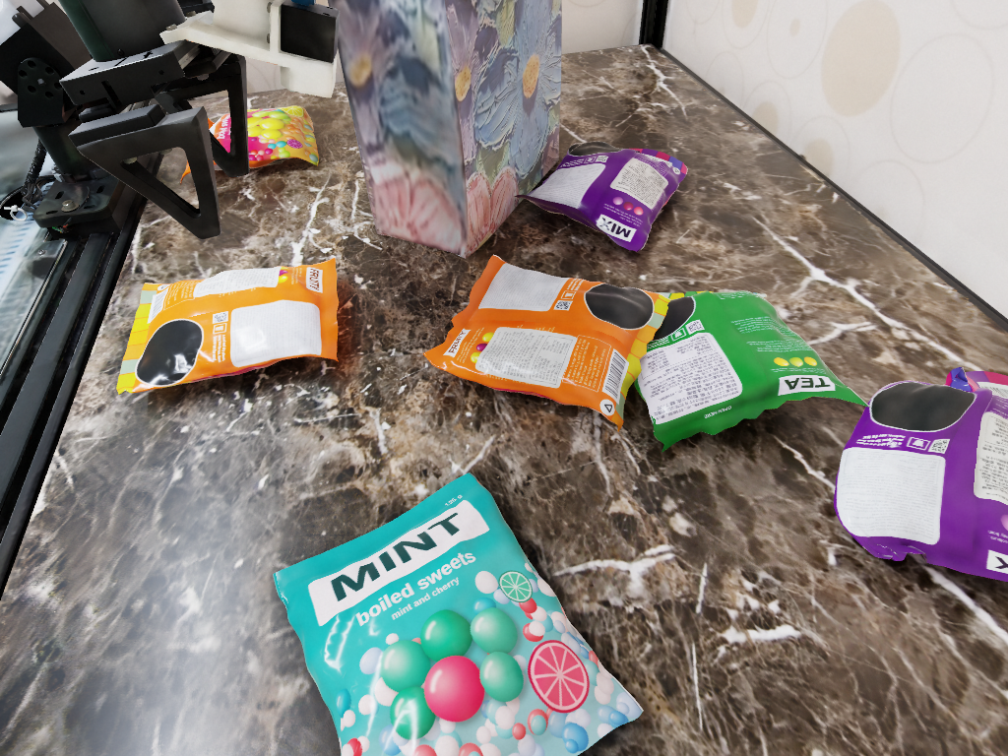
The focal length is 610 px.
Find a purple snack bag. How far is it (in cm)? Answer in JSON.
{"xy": [624, 179], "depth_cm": 57.6}
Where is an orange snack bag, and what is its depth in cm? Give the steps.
Position in the image: (196, 321)
Edges: (129, 339), (337, 308)
Span in the image = sqrt((337 - 129)**2 + (339 - 308)**2) = 210 px
True span ~ 16.0 cm
Depth = focal length * true span / span in the image = 610 * 16.0 / 210 = 46.5 cm
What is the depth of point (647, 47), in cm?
93.8
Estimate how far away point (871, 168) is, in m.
0.627
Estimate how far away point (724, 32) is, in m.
0.828
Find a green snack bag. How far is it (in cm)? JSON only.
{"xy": [743, 354], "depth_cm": 38.7}
